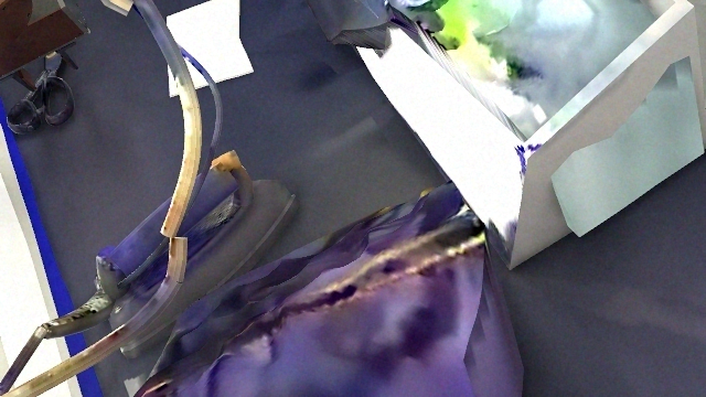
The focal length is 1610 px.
1. Need to know the nearer one: the black scissors at (53, 62) or the surface at (72, 323).
surface at (72, 323)
2. How long would a straight line from the black scissors at (53, 62) to the long blue strip at (50, 265) be? Give it in meters. Just the number.
0.35
3. Tell me which of the long blue strip at (50, 265) and the surface at (463, 367) is more distant from the lens.
long blue strip at (50, 265)
4. distance from the long white strip at (6, 160) to the surface at (463, 367)? Give it in meters. Just the number.
0.87
5. Of the two, the surface at (498, 301) and the long white strip at (6, 160), which one is farther back?
long white strip at (6, 160)
6. distance from camera to the surface at (171, 373)? Give it in meters. Just the number.
1.43
7. Estimate, in the real 3D scene, the distance from the surface at (498, 301) to the surface at (307, 330). Give it in meters. Just the number.
0.16
8. Quick one: depth of the surface at (307, 330)? Give it in meters. Just the number.
1.35
